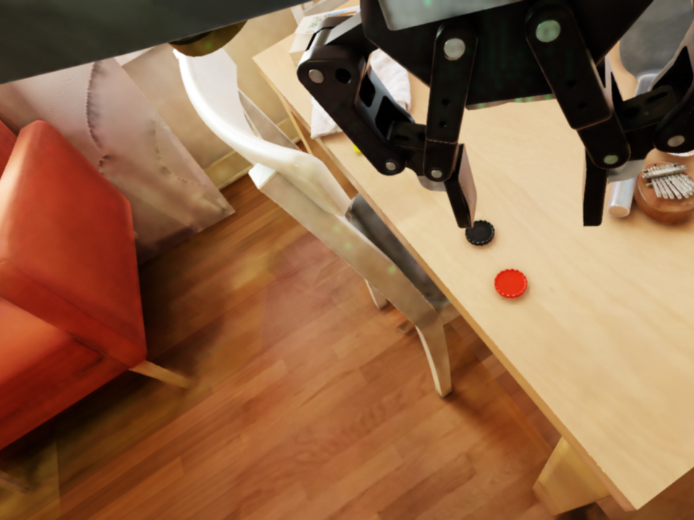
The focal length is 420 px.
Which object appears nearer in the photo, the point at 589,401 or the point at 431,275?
the point at 589,401

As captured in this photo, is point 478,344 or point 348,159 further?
point 478,344

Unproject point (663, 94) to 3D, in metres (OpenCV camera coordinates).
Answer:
(0.105, -0.055, 0.132)

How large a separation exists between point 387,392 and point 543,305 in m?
0.826

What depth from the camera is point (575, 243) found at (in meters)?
0.423

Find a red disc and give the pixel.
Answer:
(516,283)

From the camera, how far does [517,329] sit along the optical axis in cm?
39.6

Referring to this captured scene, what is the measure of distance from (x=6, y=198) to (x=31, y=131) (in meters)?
0.330

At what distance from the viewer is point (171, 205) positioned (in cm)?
163.5

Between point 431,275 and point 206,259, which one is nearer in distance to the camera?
point 431,275

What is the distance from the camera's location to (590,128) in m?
0.131

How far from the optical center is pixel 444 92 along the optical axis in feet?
0.431

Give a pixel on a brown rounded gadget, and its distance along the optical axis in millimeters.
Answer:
(666, 199), 398 millimeters

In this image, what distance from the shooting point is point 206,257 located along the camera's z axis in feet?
5.479

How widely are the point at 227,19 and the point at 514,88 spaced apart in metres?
0.114

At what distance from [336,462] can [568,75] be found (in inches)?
45.33

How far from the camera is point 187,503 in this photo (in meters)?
1.177

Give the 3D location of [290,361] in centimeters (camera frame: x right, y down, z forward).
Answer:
(-17.0, 31.3, 130.7)

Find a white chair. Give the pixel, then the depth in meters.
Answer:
[206, 75], 0.562 meters

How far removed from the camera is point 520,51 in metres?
0.119
